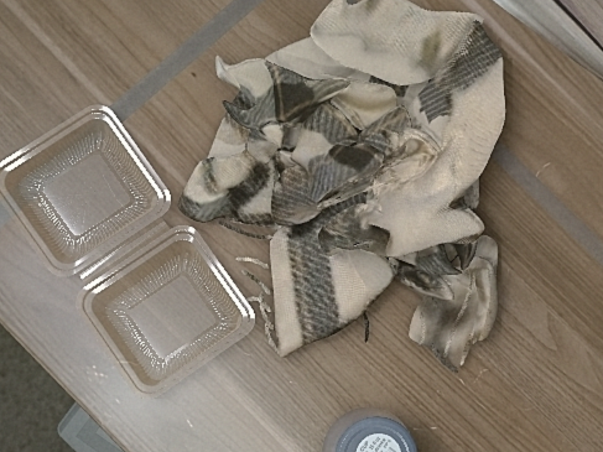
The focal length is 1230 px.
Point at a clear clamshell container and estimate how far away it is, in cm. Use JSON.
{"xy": [173, 278], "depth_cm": 120.2}
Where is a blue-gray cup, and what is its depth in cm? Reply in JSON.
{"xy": [374, 435], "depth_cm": 104.7}
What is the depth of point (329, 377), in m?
1.209
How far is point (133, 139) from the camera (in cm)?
122.1
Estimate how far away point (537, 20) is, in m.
1.282
